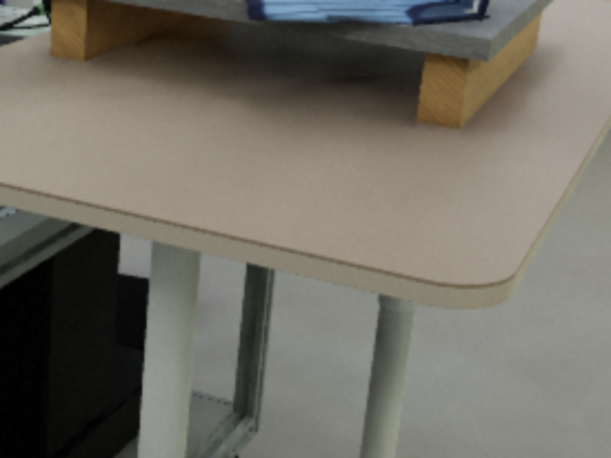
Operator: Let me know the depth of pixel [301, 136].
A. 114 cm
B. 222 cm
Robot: A
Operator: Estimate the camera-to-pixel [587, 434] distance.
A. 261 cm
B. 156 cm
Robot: A
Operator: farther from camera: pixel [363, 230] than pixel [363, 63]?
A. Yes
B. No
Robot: B
